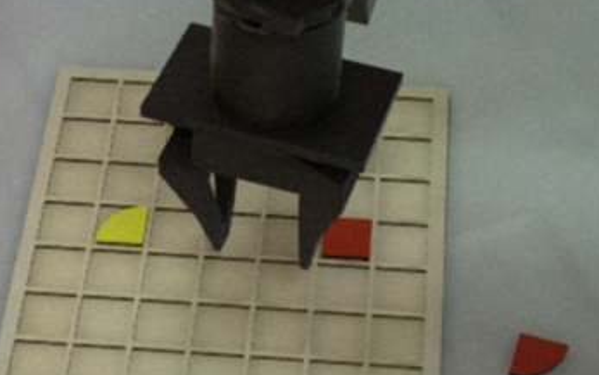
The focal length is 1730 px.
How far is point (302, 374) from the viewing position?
2.773ft

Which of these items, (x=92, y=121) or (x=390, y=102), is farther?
(x=92, y=121)

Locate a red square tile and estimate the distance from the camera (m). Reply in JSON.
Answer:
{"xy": [353, 230], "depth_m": 0.900}

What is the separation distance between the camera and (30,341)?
33.77 inches

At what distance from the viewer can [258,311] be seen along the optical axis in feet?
2.860

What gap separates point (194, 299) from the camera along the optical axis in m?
0.873

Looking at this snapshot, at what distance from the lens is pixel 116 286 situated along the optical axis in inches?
34.71

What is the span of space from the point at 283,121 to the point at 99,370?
0.183 m

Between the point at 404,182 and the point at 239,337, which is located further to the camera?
the point at 404,182

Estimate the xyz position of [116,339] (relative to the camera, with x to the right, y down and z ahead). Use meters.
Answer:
(-0.091, 0.076, 0.861)

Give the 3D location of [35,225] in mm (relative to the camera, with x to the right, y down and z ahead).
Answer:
(-138, 20, 903)

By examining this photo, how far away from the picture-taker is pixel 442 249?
0.894 m

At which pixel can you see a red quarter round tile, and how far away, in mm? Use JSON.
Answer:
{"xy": [529, 365], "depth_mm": 851}

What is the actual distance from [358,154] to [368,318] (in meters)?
0.151

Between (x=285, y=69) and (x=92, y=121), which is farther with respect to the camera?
(x=92, y=121)

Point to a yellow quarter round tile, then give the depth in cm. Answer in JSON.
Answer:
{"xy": [126, 222], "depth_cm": 90.3}

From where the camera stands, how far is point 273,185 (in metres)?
0.760

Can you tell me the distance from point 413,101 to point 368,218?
0.294 ft

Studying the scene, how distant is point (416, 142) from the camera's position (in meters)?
0.944

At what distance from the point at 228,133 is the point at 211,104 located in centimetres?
1.8
